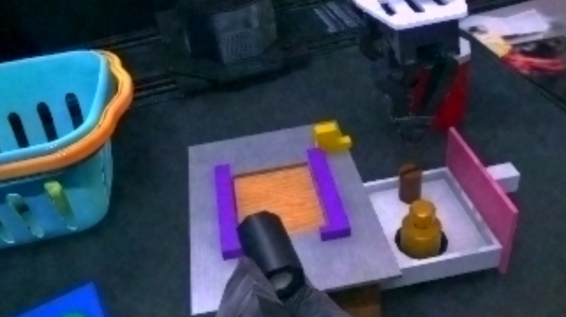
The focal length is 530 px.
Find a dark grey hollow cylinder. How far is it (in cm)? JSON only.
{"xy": [281, 261], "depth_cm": 18.5}
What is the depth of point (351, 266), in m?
0.330
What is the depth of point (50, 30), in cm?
86.1
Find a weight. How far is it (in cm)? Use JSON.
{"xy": [418, 243], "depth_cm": 39.8}
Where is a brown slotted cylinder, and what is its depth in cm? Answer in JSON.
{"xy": [408, 189], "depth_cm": 43.9}
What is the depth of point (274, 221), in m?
0.205
